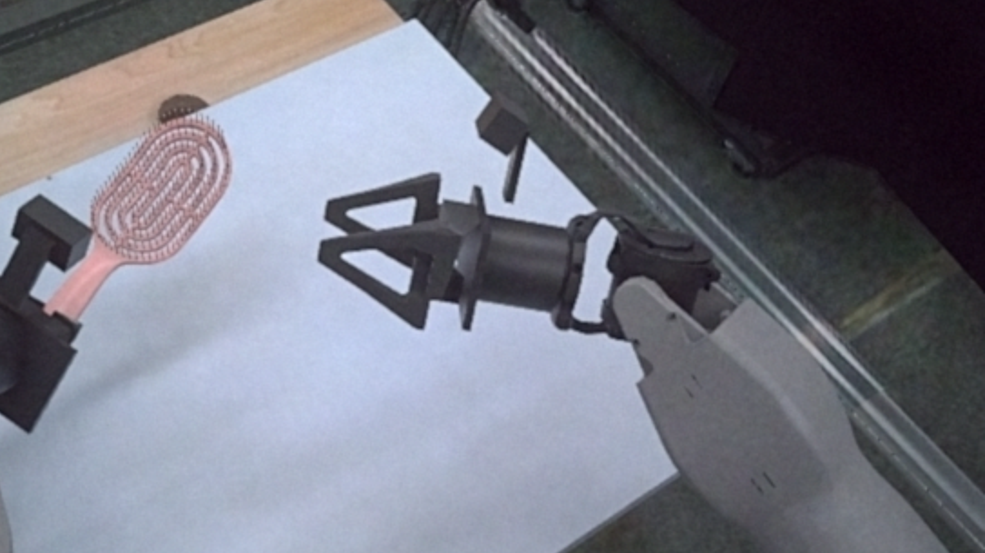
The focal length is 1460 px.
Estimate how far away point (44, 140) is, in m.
1.242
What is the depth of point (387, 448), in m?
1.114
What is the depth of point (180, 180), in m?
1.062
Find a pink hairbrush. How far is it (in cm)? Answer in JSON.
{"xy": [66, 300], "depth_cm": 101.3}
